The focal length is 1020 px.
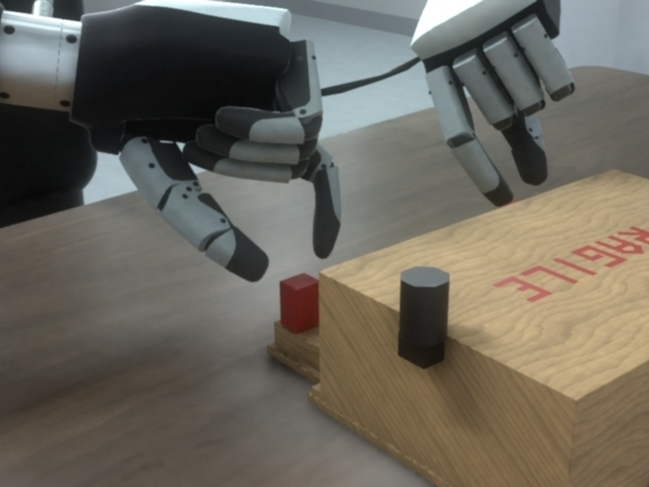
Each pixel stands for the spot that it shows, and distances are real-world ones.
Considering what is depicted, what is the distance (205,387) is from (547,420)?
207mm

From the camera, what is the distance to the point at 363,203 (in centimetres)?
78.5

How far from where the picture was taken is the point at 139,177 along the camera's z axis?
53.8 centimetres

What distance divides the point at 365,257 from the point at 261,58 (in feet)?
0.38

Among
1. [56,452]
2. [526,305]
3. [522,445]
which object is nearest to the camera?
[522,445]

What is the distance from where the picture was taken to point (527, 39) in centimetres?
58.1

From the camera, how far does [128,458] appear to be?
47.8cm

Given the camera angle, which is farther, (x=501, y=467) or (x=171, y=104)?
(x=171, y=104)

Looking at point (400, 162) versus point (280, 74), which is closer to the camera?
point (280, 74)

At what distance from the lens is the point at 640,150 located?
90.3cm

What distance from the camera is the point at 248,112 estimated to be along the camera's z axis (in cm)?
51.4

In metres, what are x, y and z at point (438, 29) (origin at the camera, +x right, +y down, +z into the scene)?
(0.067, -0.126, 0.599)

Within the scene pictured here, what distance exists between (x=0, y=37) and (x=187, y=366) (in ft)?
0.64

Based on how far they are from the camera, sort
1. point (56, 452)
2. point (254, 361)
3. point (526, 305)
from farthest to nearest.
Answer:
point (254, 361) > point (56, 452) > point (526, 305)

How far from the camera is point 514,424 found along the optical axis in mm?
406

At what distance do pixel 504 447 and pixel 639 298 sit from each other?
0.324ft

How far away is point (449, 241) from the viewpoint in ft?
1.70

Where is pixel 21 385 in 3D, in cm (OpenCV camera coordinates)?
(-16.0, 7.5, 54.0)

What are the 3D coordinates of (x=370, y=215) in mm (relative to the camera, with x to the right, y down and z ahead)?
(34, -21, 762)

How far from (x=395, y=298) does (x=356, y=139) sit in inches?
19.47

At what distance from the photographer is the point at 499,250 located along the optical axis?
505 millimetres

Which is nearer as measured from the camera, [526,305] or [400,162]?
[526,305]

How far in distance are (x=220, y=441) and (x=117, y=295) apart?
18.1 cm
